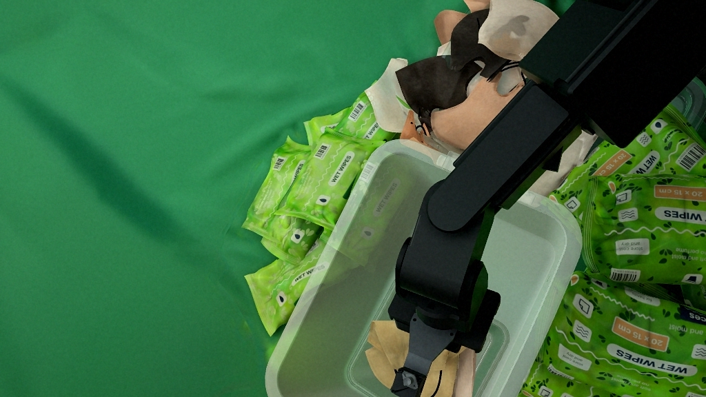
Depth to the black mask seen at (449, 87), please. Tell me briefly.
It's 90.2 centimeters away.
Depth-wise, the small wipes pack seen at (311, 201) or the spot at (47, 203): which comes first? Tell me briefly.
The small wipes pack seen at (311, 201), by the look of it.
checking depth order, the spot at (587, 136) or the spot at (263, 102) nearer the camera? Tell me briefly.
Closer: the spot at (587, 136)
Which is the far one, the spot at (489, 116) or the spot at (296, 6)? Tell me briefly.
The spot at (296, 6) is deeper.
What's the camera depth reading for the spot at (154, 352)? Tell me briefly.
Roughly 99.1 centimeters from the viewpoint.
